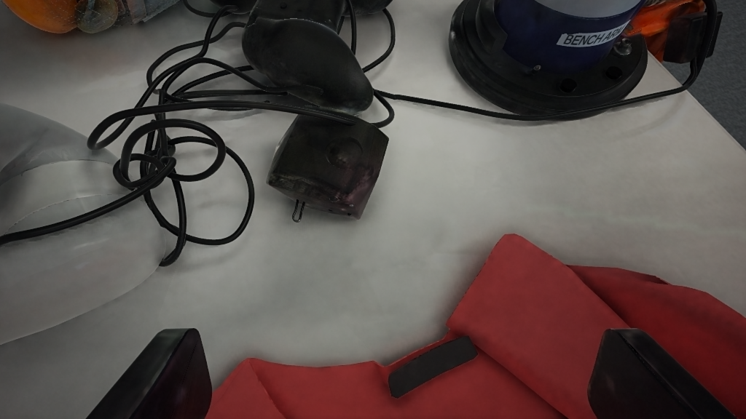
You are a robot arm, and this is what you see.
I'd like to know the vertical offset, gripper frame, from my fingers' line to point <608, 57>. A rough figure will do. 7 cm up
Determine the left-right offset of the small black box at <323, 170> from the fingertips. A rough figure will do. 3 cm left
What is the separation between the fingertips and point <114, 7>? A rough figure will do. 40 cm
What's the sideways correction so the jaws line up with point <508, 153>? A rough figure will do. 10 cm right
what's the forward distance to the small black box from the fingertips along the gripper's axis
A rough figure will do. 12 cm
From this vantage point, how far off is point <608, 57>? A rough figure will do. 28 cm
